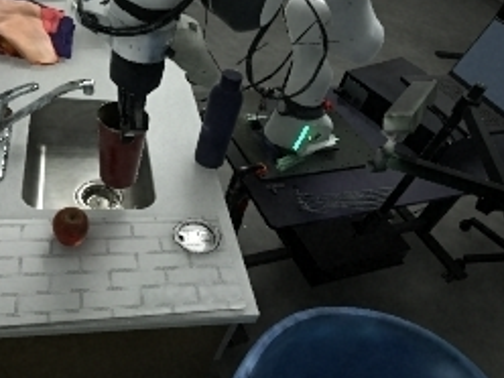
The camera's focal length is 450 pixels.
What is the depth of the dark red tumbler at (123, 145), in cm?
78.0
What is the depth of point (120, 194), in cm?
113.4
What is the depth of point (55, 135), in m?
1.190
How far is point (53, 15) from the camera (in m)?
1.292
